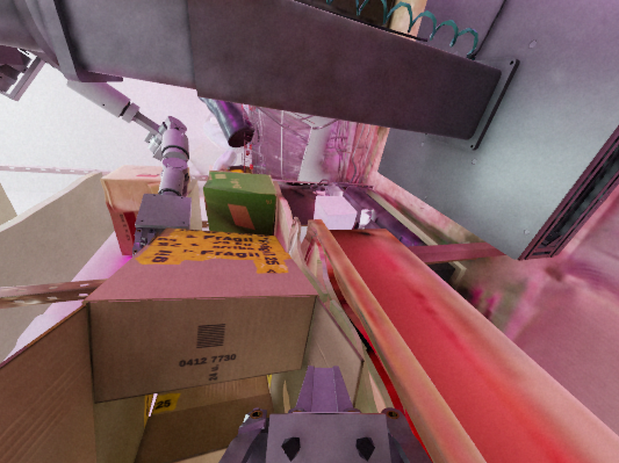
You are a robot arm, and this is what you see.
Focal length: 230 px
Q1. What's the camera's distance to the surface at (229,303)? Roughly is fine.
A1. 0.23m

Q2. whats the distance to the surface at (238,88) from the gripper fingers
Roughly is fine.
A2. 0.40m

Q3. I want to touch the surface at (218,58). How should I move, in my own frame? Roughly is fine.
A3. 0.15m to the left; 0.37m up; 0.11m forward

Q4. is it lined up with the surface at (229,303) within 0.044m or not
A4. no

